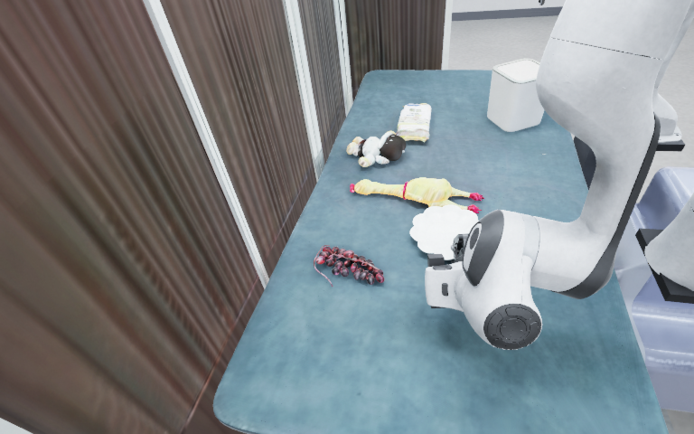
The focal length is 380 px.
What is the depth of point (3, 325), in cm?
40.0
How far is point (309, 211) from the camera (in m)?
0.99
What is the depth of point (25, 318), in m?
0.42
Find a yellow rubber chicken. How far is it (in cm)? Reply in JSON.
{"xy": [436, 196], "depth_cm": 91.6}
